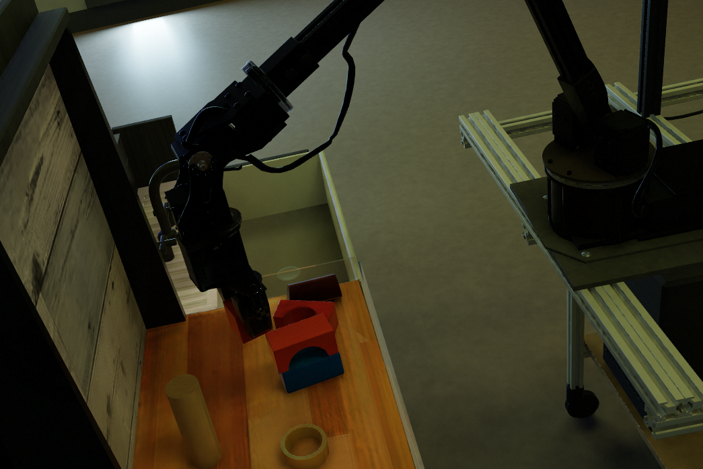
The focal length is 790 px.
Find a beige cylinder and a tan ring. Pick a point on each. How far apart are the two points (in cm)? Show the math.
Beige cylinder: at (188, 407), depth: about 66.9 cm
Tan ring: at (298, 464), depth: about 68.1 cm
Gap across the image: about 10.7 cm
Depth gap = 68.1 - 66.9 = 1.2 cm
Straight-line distance = sqrt(gap across the image^2 + depth gap^2) = sqrt(10.7^2 + 1.2^2) = 10.8 cm
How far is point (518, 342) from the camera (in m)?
1.53
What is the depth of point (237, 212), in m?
0.65
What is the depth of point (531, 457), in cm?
130.3
